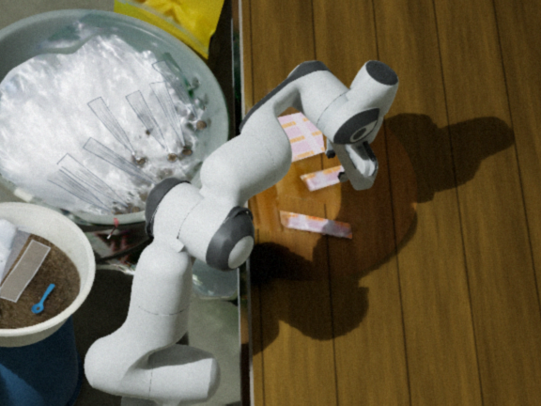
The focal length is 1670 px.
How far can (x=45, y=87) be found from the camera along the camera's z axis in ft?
11.902

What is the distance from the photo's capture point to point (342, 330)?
3.257 metres

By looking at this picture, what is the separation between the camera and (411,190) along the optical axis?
11.418ft

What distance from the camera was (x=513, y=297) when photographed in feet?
10.986

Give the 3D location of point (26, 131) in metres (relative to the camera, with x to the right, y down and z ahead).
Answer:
(-0.520, -0.153, 3.559)

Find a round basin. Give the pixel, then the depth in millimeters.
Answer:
(20, 214), 3285 millimeters

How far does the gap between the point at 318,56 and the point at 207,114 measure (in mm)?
278

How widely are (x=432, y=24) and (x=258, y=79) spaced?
1.439 ft

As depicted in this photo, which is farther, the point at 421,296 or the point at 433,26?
the point at 433,26

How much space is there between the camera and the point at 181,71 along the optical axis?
375.2cm

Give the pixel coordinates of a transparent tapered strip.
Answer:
[173, 114]

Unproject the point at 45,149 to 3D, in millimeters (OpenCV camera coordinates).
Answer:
(-475, -112, 3525)

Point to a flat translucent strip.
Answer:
(34, 260)

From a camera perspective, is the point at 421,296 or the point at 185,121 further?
the point at 185,121

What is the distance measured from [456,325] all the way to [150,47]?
0.989 m

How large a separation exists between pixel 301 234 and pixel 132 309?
49.7 centimetres

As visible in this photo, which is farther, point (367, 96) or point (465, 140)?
point (465, 140)

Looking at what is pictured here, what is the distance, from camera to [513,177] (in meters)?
3.531

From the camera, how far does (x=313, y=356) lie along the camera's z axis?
10.545ft

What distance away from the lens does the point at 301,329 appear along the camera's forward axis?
324.8 centimetres
